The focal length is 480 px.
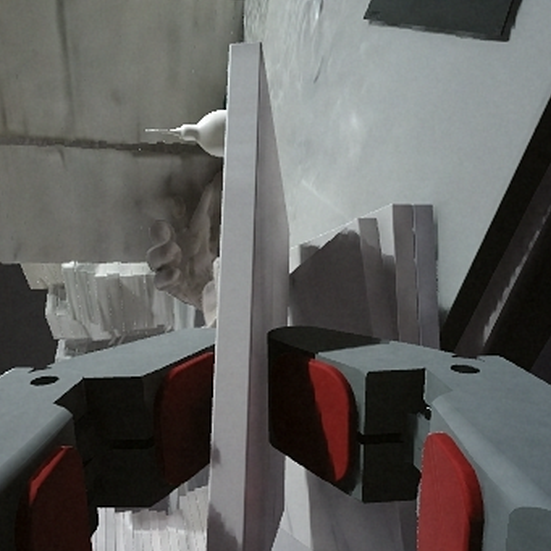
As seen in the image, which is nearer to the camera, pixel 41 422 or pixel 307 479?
pixel 41 422

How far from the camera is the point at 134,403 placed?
108mm

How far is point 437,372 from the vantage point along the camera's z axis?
10.5 cm

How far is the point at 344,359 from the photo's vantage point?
0.389 ft

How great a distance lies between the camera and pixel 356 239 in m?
0.201

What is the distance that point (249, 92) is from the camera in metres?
0.136

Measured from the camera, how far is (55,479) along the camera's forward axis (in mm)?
72

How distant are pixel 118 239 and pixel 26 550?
1.934 ft

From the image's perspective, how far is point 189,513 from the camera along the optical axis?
51.8 cm

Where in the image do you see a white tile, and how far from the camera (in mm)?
(233, 527), 106 mm

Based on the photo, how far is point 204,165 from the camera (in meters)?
0.594

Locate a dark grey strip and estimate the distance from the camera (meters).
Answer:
(475, 10), 0.175 meters

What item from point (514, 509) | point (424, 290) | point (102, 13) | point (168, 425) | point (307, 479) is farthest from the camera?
point (102, 13)

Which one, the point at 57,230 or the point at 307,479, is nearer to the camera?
the point at 307,479

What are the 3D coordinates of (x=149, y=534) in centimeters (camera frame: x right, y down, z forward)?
(-13.4, 27.5, 48.5)

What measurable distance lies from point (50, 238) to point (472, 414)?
0.605 meters

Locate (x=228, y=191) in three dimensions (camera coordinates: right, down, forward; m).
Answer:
(-0.013, -0.022, 0.129)

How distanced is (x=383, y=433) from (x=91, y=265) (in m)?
1.136

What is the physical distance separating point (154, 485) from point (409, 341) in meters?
0.115
